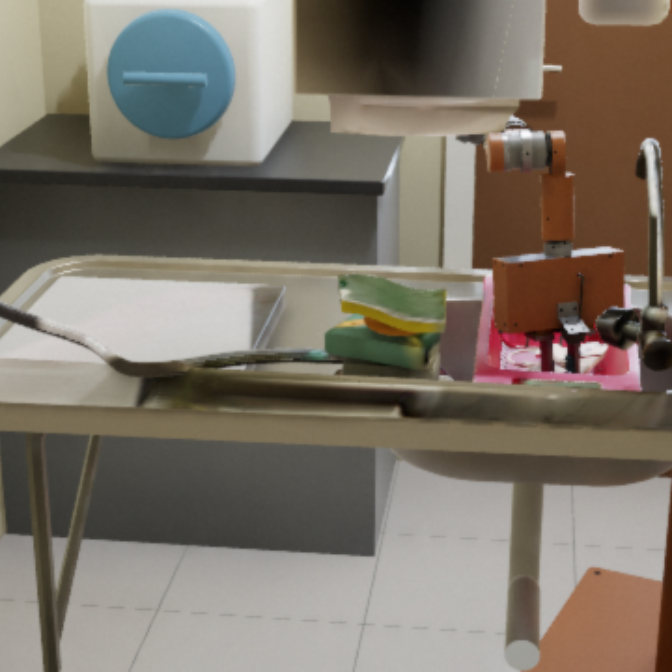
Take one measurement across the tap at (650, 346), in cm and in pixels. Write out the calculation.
Actual size ~ 7.3 cm
Edges: (642, 309), (656, 371)
Size in the image = sqrt((656 - 642)**2 + (371 - 309)**2) = 64 px
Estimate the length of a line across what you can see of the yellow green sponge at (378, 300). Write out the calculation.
Actual size ~ 12.1 cm
Edges: (339, 292), (445, 314)
Size in the image = sqrt((445 - 339)**2 + (314 - 292)**2) = 108 px
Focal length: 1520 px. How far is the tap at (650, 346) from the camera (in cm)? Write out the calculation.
Depth = focal length * actual size / size in the image = 1520 * 7.3 / 64 = 173.4 cm
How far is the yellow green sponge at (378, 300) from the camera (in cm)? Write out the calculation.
Depth = focal length * actual size / size in the image = 1520 * 12.1 / 108 = 170.3 cm
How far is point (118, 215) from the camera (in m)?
3.22
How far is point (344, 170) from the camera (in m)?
3.17
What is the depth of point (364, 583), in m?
3.32
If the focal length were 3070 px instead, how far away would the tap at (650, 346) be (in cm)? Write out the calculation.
Depth = focal length * actual size / size in the image = 3070 * 7.3 / 64 = 350.2 cm
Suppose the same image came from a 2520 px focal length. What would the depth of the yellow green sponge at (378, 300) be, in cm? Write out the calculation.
Depth = focal length * actual size / size in the image = 2520 * 12.1 / 108 = 282.3 cm
